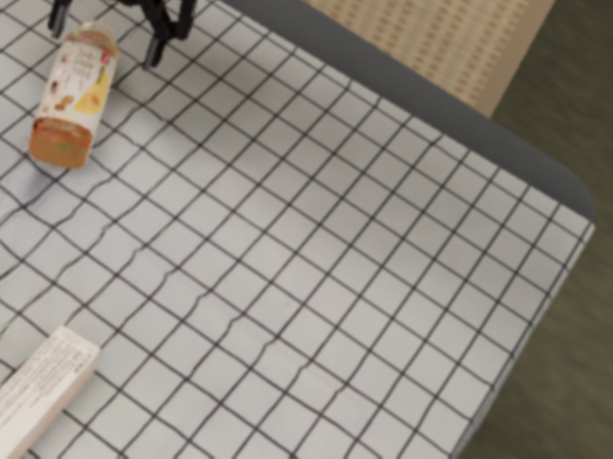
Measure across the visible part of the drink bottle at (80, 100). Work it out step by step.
True span ≈ 6.0 cm
Edge pixels: (44, 89), (103, 107)
Apparent span = sqrt((103 - 44)^2 + (107 - 89)^2) = 62 px
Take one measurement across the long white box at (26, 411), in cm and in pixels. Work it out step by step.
True span ≈ 5.1 cm
Edge pixels: (1, 388), (45, 429)
Apparent span = sqrt((45 - 1)^2 + (429 - 388)^2) = 60 px
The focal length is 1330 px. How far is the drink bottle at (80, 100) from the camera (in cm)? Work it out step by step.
Distance from the camera = focal length * true span / apparent span = 1330 * 6.0 / 62 = 128.7 cm
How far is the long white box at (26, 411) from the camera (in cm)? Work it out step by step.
Distance from the camera = focal length * true span / apparent span = 1330 * 5.1 / 60 = 113.0 cm
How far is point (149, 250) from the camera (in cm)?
126.1
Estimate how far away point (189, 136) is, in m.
1.380
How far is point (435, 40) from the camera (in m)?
1.950
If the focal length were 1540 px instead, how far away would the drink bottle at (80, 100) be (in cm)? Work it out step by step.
Distance from the camera = focal length * true span / apparent span = 1540 * 6.0 / 62 = 149.0 cm
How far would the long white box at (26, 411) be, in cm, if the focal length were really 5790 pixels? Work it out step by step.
Distance from the camera = focal length * true span / apparent span = 5790 * 5.1 / 60 = 492.1 cm
